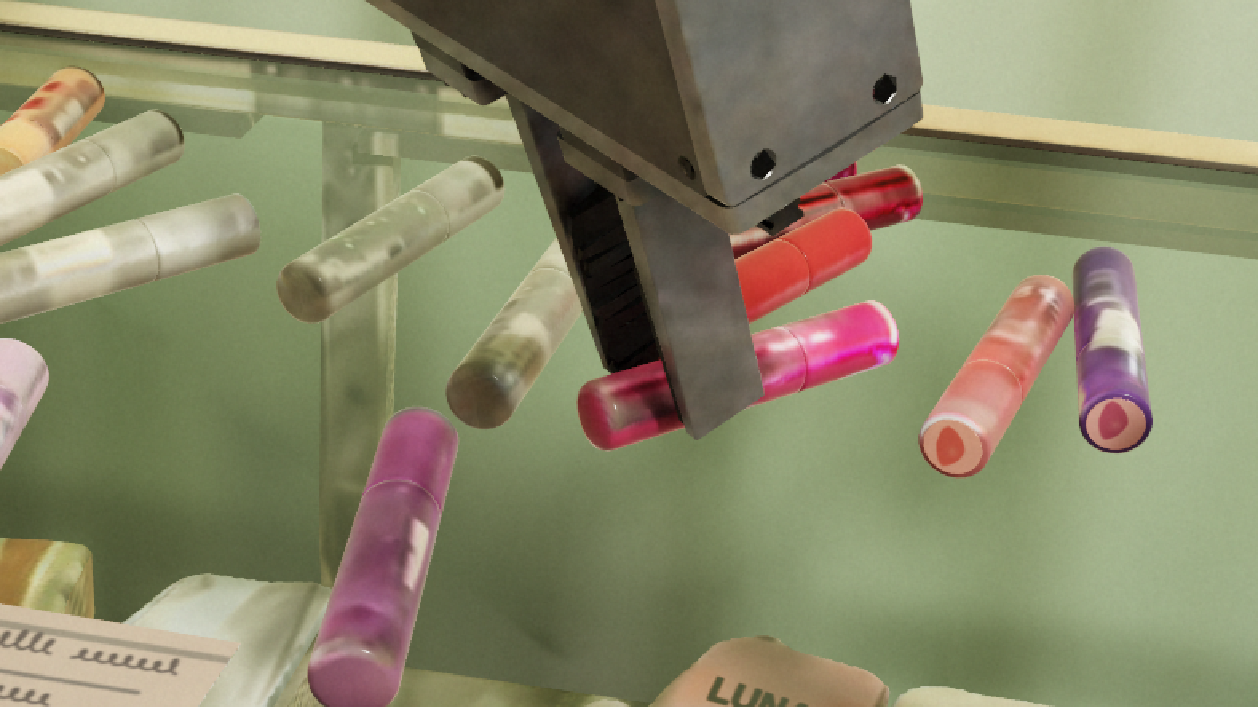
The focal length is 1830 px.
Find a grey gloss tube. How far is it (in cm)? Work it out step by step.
Pixel: (75, 171)
Edge pixels: (3, 174), (31, 231)
Size in the image = sqrt((31 - 3)^2 + (231 - 174)^2) = 64 px
Actual size ≈ 1.7 cm
Distance = focal length * actual size / size in the image = 1830 * 1.7 / 64 = 48.6 cm
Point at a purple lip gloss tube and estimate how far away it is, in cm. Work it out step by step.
Pixel: (377, 548)
Edge pixels: (333, 585), (418, 611)
Size in the image = sqrt((418 - 333)^2 + (611 - 585)^2) = 89 px
Actual size ≈ 1.7 cm
Distance = focal length * actual size / size in the image = 1830 * 1.7 / 89 = 35.0 cm
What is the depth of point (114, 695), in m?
0.334
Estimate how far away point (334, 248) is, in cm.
47.0
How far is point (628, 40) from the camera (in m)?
0.298
